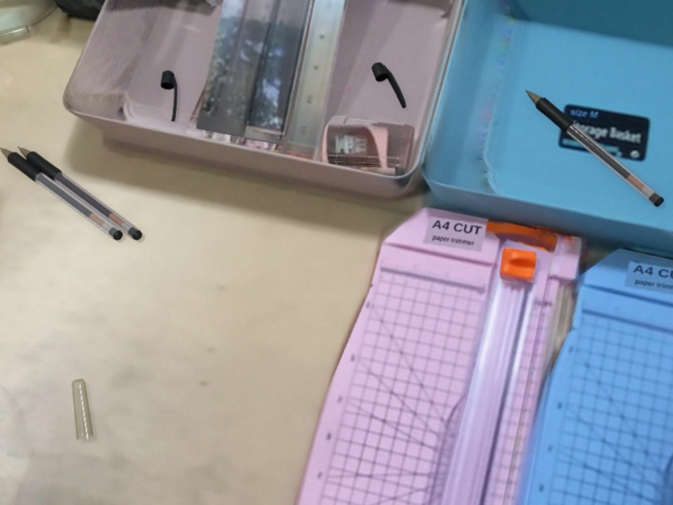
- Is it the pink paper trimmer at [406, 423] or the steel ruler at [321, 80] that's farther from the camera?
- The steel ruler
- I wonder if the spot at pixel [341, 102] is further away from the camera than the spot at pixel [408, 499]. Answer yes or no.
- Yes
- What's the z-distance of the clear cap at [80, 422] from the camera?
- 63.7 cm
